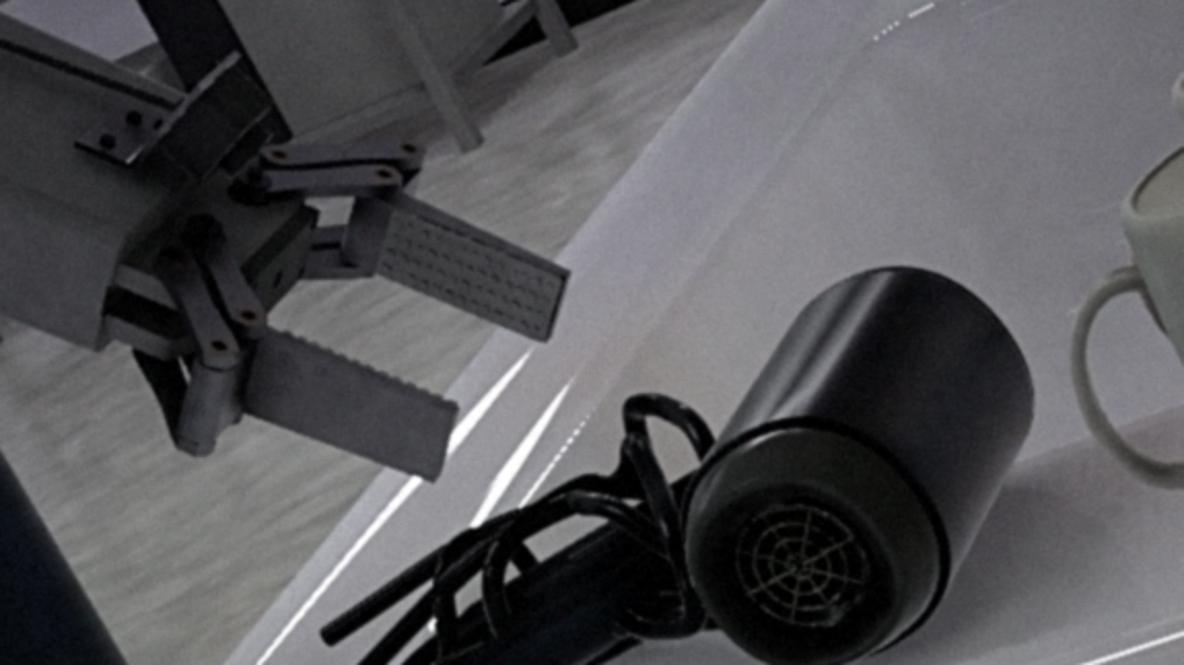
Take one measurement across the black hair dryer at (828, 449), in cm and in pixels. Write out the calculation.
True size ≈ 7.4 cm
Endpoints: (749, 389), (967, 553)
Size in the image = √((967 − 749)² + (553 − 389)²) = 273 px
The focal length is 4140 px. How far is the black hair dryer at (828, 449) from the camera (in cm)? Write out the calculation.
Depth = focal length × true size ÷ size in the image = 4140 × 7.4 ÷ 273 = 112.2 cm
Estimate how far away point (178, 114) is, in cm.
114.7
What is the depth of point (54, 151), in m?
1.161
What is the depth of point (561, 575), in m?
1.173
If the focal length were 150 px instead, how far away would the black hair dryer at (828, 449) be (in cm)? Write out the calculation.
Depth = focal length × true size ÷ size in the image = 150 × 7.4 ÷ 273 = 4.1 cm
